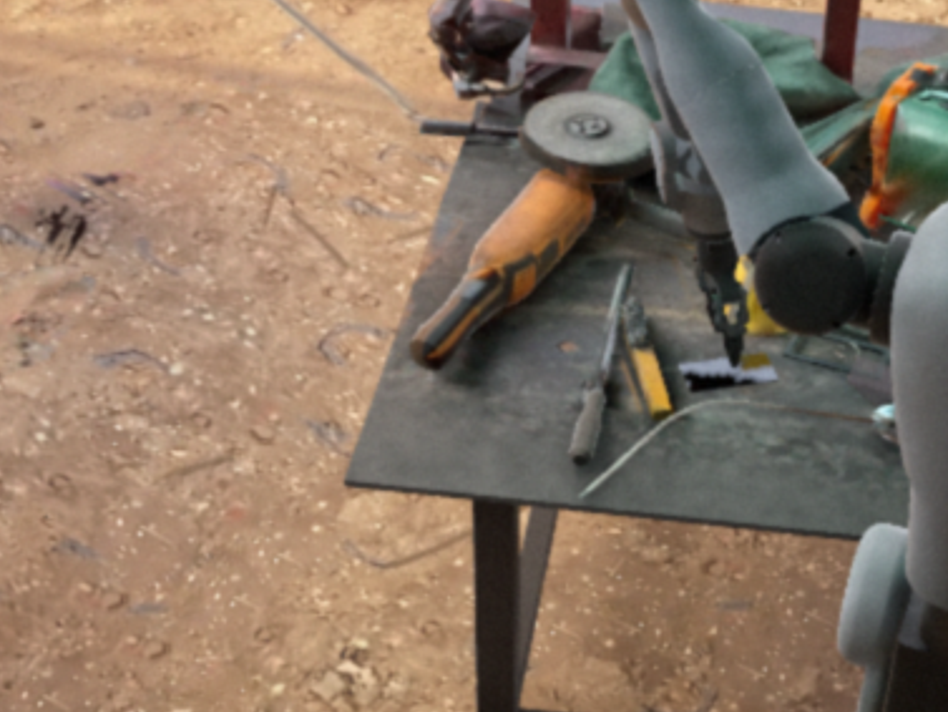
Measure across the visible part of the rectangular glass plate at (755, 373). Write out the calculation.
Physical size: about 10.8 cm
Opposite edges: (683, 379), (771, 366)
Apparent size = sqrt((771 - 683)^2 + (379 - 366)^2) = 89 px
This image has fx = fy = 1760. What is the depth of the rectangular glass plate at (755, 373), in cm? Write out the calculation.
Distance = focal length * physical size / apparent size = 1760 * 10.8 / 89 = 213.6 cm
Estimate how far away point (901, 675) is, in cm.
170.4
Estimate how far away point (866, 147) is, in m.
2.352
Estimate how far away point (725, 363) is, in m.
2.105
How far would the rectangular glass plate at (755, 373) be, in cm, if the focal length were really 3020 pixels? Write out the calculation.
Distance = focal length * physical size / apparent size = 3020 * 10.8 / 89 = 366.5 cm
